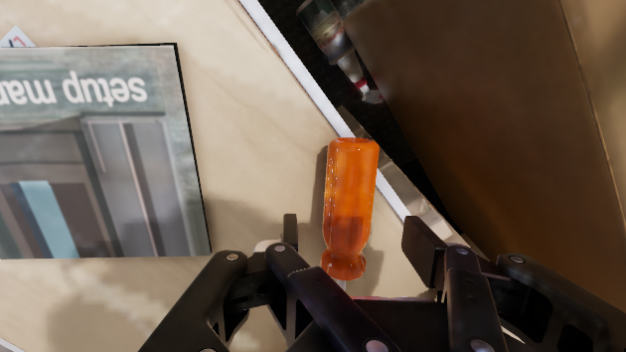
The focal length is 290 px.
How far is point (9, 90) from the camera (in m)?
0.163
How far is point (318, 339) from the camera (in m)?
0.076
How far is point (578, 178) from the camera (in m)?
0.229
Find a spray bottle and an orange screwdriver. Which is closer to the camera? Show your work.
Spray bottle: at (329, 27), depth ~ 70.2 cm
Orange screwdriver: at (338, 220), depth ~ 16.8 cm
Comparison: 16.8 < 70.2
Answer: orange screwdriver
